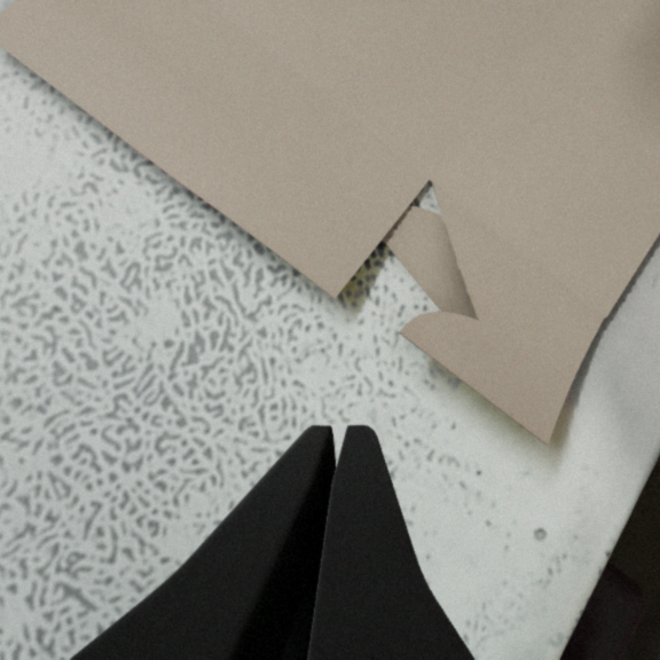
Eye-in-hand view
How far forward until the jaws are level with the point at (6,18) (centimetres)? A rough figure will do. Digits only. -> 14
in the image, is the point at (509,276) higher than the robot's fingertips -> yep
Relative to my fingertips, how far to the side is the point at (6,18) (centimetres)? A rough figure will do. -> left 11
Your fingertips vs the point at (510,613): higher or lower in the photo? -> higher
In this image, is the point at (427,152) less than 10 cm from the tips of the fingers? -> nope
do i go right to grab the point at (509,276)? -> yep
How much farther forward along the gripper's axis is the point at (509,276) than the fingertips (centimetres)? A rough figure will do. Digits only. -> 13
